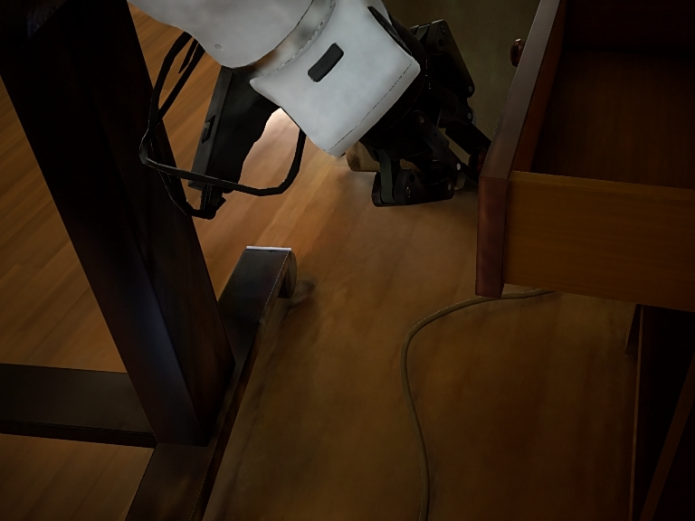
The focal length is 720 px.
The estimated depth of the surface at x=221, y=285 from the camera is 46 inches.
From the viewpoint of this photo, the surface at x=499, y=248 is 19 inches away.
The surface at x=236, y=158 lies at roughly 18 inches from the camera.
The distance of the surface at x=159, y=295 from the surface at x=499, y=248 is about 13 inches.
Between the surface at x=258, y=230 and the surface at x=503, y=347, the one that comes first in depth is the surface at x=503, y=347.
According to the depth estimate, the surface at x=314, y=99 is 14 inches from the camera.
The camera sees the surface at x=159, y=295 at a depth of 26 inches.
